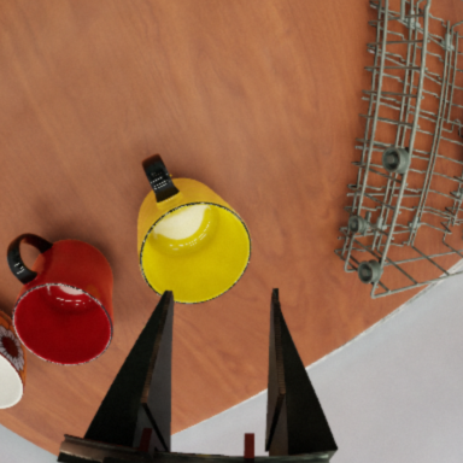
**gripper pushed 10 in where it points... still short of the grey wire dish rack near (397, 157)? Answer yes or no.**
No

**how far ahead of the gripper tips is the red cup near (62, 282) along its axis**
1.4 in

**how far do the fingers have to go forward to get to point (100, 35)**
5.3 in

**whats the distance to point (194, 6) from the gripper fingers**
10.0 in

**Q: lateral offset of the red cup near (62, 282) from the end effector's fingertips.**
Left by 4.8 in

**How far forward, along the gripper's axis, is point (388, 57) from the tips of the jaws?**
9.8 in

